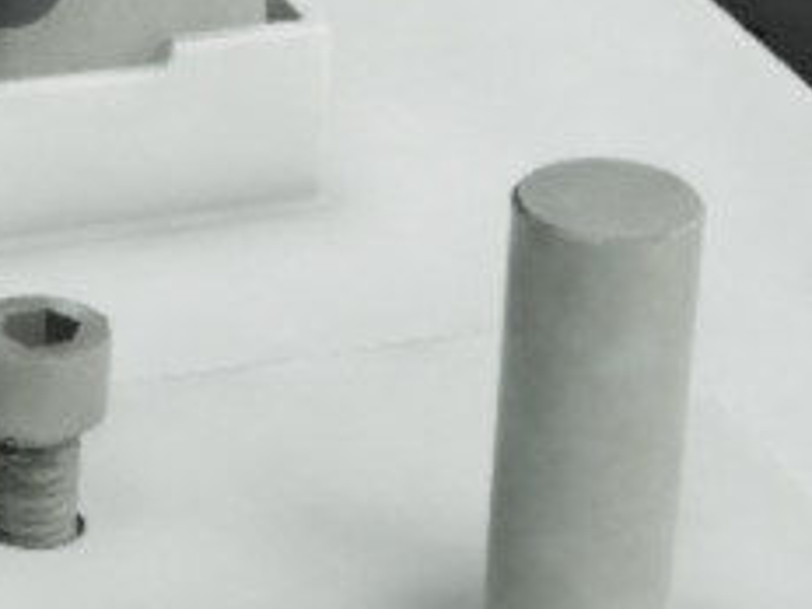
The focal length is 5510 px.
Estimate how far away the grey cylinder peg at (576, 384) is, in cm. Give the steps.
Real size ≈ 1.6 cm
Edges: (497, 379), (688, 393)
Size in pixels = √((688 − 497)² + (393 − 379)²) = 192 px
Depth = focal length × real size / size in pixels = 5510 × 1.6 / 192 = 45.9 cm
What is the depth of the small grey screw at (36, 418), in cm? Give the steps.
Real size ≈ 2.2 cm
Edges: (36, 294), (36, 549)
Size in pixels = 549 − 294 = 255 px
Depth = focal length × real size / size in pixels = 5510 × 2.2 / 255 = 47.5 cm
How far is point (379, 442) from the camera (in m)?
0.503
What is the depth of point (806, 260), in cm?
55.9
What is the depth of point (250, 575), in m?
0.479
